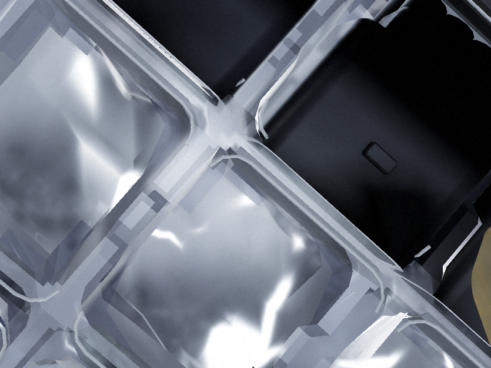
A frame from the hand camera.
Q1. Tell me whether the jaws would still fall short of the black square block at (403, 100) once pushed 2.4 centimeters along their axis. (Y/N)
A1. Y

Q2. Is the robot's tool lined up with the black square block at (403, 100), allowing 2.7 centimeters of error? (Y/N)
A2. N

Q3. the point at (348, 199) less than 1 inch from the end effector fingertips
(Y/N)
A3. N

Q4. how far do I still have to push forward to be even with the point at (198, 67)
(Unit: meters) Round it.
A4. 0.06 meters

